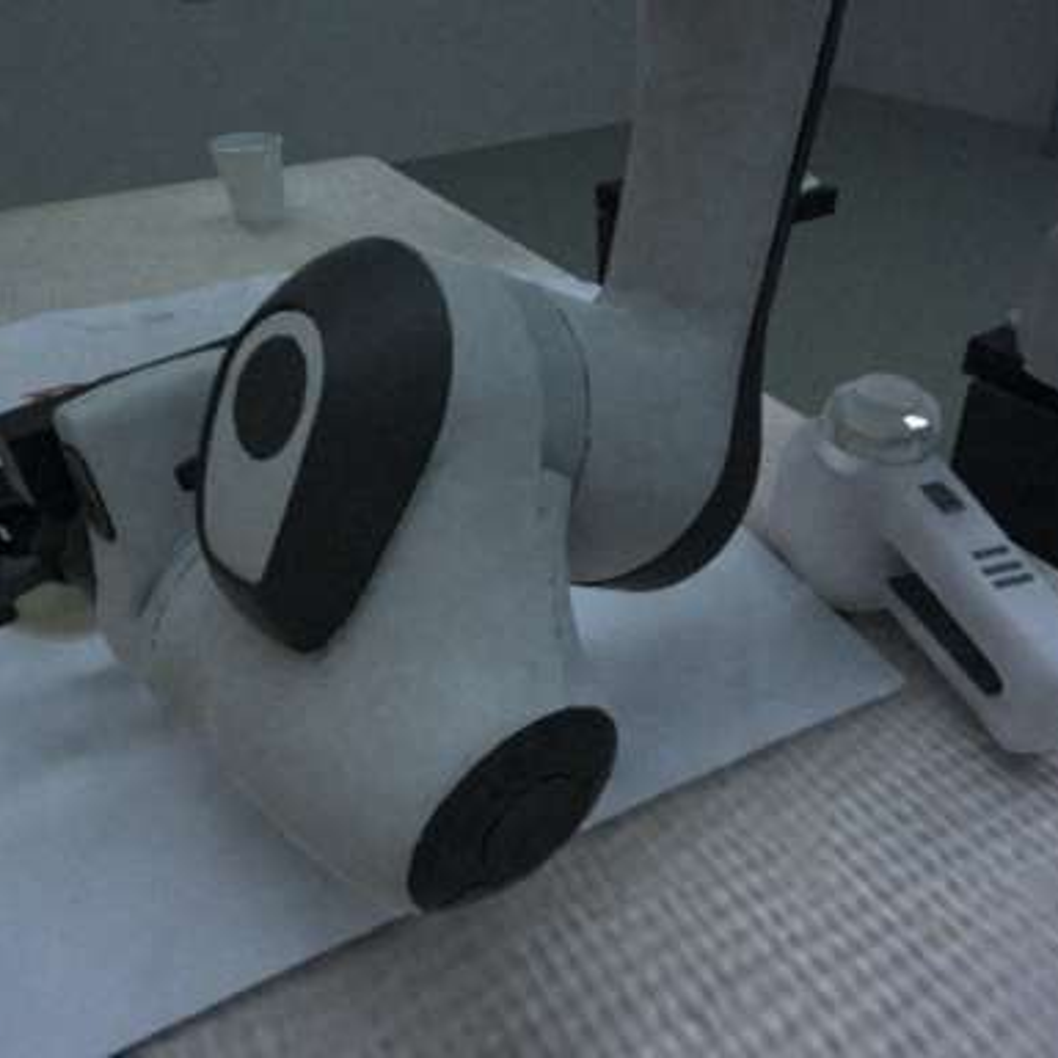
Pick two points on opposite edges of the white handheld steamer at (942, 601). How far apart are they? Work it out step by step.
Real span ~ 18.4 cm
Opposite edges: (817, 416), (1042, 749)
Span in the image = sqrt((1042 - 817)**2 + (749 - 416)**2) = 402 px
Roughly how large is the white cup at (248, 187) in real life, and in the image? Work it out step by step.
Real span ~ 10.5 cm
Opposite edges: (244, 132), (252, 228)
Span in the image = sqrt((252 - 244)**2 + (228 - 132)**2) = 96 px
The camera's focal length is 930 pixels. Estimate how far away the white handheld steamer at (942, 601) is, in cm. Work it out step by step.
Depth = focal length * real span / span in the image = 930 * 18.4 / 402 = 42.6 cm
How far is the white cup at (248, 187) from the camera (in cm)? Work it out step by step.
Depth = focal length * real span / span in the image = 930 * 10.5 / 96 = 101.7 cm
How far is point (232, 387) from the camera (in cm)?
24.4
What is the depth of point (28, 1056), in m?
0.302
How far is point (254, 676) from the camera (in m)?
0.252
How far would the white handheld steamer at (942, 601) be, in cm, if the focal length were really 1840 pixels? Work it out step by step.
Depth = focal length * real span / span in the image = 1840 * 18.4 / 402 = 84.2 cm
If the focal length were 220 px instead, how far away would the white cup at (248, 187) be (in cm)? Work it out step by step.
Depth = focal length * real span / span in the image = 220 * 10.5 / 96 = 24.1 cm
